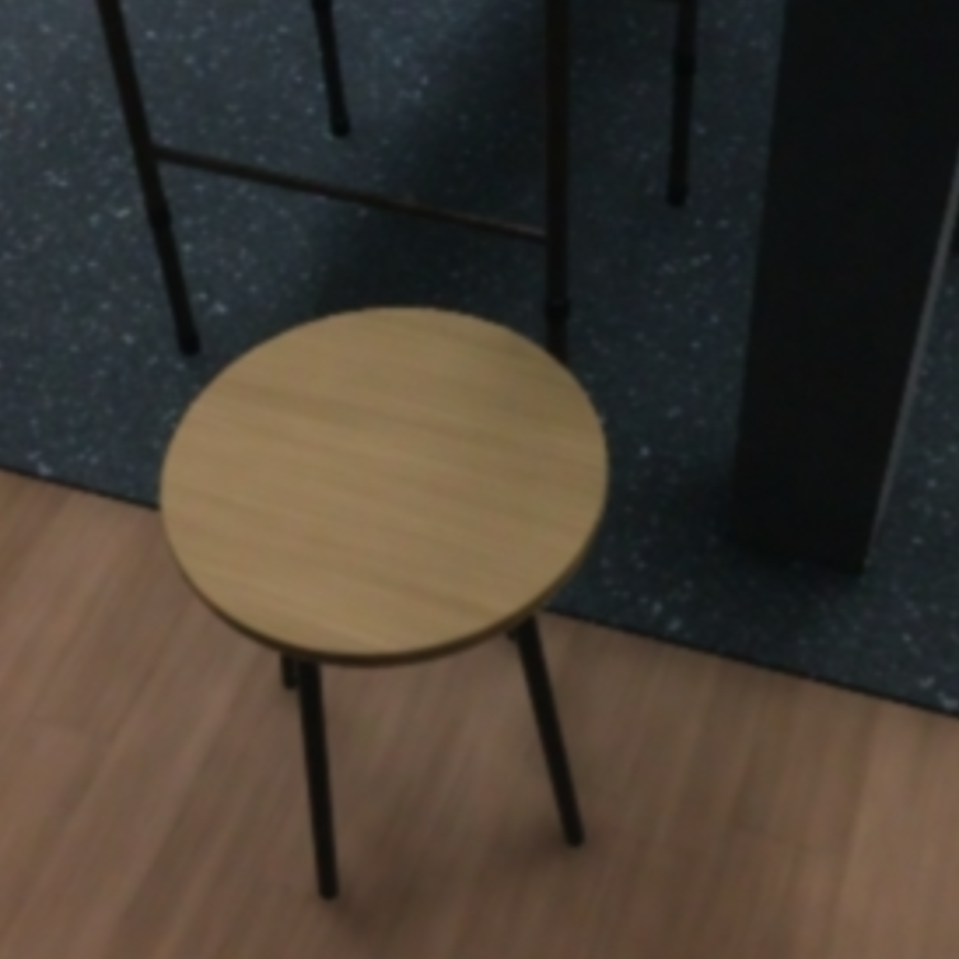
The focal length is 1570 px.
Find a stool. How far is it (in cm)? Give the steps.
Location: (425, 481)
Endpoints: (231, 628), (587, 552)
Apparent span = √((587 − 231)² + (628 − 552)²) = 364 px
Physical span ≈ 25.9 cm
Distance = focal length × physical span / apparent span = 1570 × 25.9 / 364 = 111.7 cm
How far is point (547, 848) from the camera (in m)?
1.451
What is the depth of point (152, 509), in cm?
176.3
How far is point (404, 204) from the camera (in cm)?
156.6
